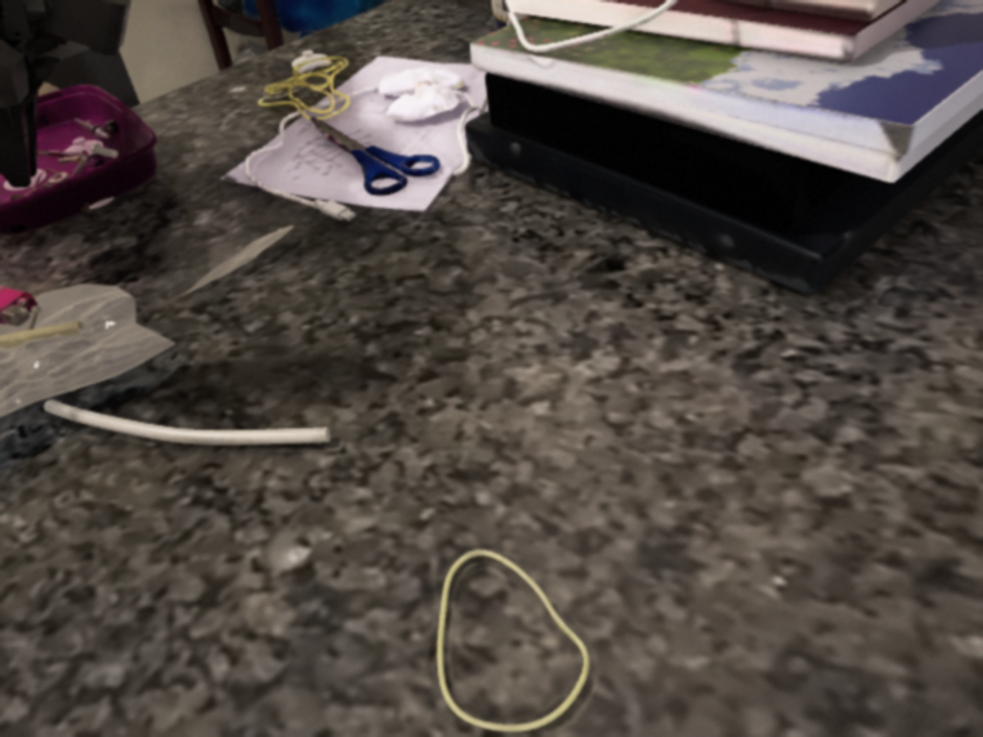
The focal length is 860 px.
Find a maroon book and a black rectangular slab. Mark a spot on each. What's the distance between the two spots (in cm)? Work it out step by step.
Maroon book: at (779, 33), depth ≈ 43.4 cm
Black rectangular slab: at (744, 192), depth ≈ 44.1 cm
Offset across the image ≈ 8.0 cm
Depth offset = 44.1 − 43.4 = 0.7 cm
Straight-line distance = √(offset across the image² + depth offset²) = √(8.0² + 0.7²) = 8.0 cm
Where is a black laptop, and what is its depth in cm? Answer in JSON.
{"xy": [863, 212], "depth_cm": 44.5}
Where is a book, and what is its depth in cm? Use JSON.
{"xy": [777, 140], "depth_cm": 41.0}
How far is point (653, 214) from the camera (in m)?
0.485
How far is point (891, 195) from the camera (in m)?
0.454
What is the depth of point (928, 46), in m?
0.423
